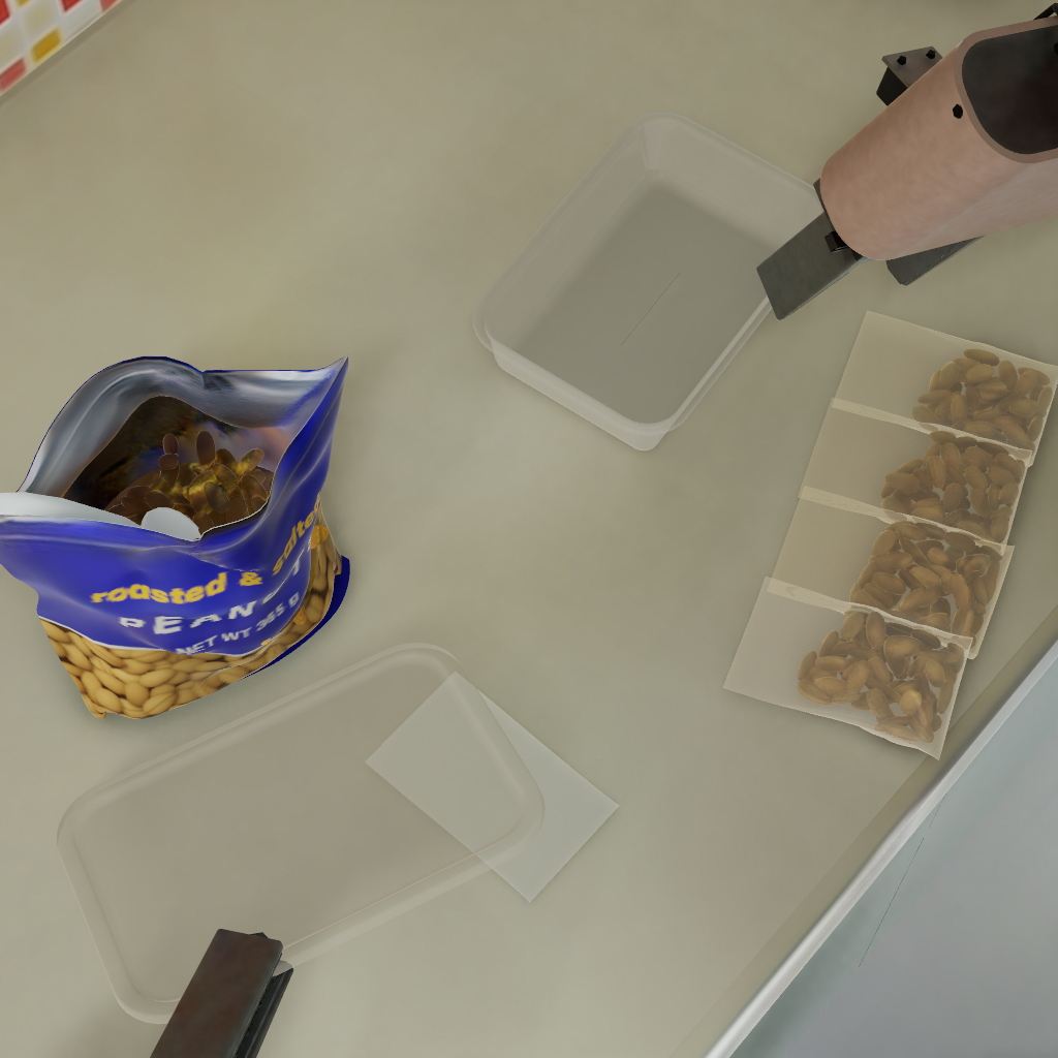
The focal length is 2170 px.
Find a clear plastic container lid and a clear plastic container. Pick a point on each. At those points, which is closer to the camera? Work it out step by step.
Clear plastic container lid: at (135, 848), depth ≈ 82.5 cm
Clear plastic container: at (607, 280), depth ≈ 107.9 cm
Compare the depths: 82.5 < 107.9
Answer: clear plastic container lid
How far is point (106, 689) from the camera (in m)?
0.94
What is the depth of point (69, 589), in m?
0.86
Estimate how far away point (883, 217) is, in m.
0.83
